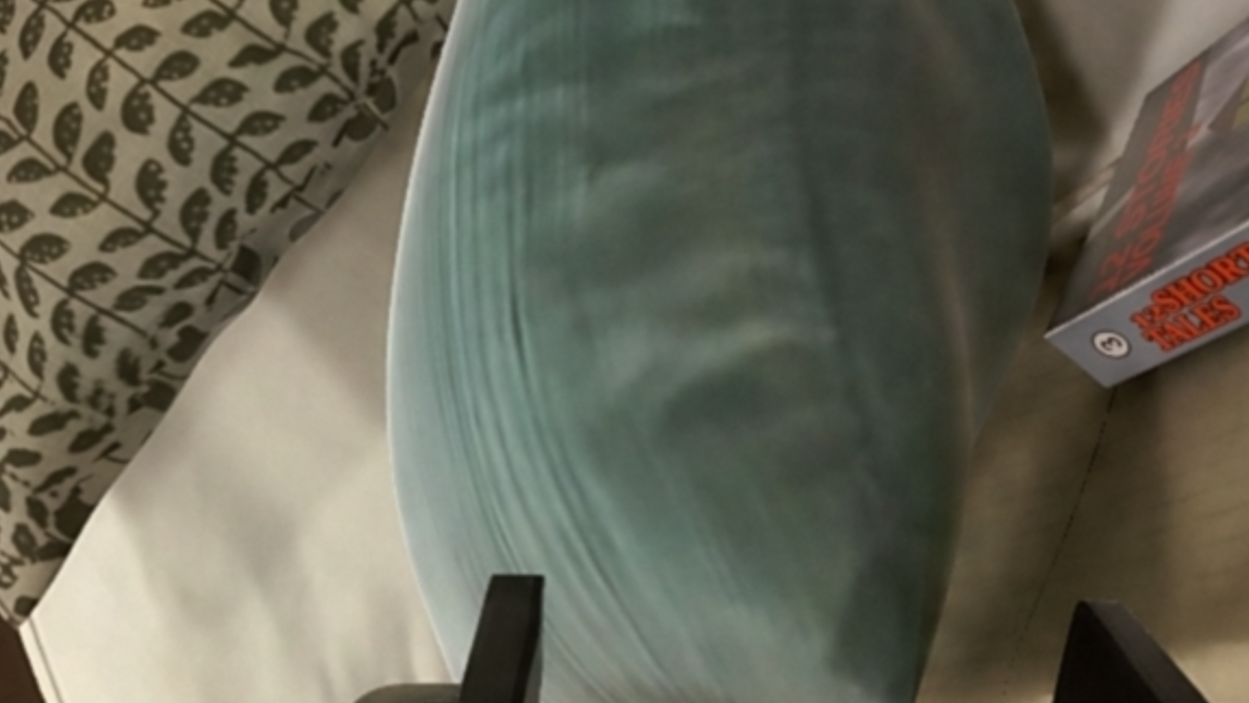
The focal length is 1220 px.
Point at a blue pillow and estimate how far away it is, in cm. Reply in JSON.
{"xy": [819, 203], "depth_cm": 20.6}
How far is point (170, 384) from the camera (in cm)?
49.9
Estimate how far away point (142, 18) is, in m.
0.43
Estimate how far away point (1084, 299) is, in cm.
31.3
